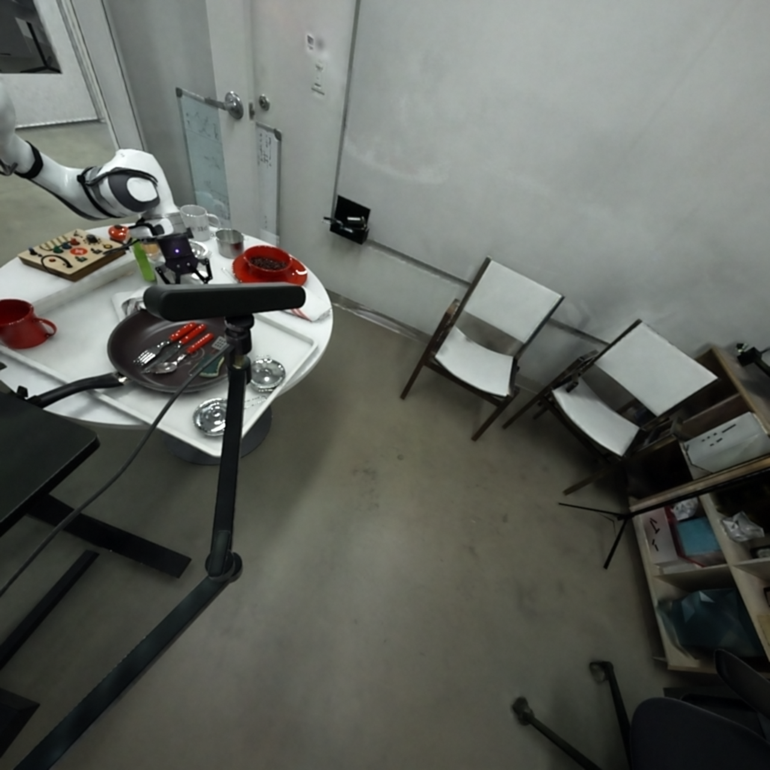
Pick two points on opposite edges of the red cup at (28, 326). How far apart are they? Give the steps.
Real span ≈ 10.7 cm
Endpoints: (28, 301), (28, 348)
Span in pixels = 348 − 301 = 47 px
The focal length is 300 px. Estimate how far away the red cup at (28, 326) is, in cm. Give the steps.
Distance = focal length × real span ÷ span in pixels = 300 × 10.7 ÷ 47 = 68.3 cm
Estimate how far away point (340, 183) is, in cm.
166.9
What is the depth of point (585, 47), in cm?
109.9
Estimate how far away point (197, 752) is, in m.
0.87
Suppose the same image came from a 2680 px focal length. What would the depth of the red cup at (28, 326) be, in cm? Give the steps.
Distance = focal length × real span ÷ span in pixels = 2680 × 10.7 ÷ 47 = 610.1 cm
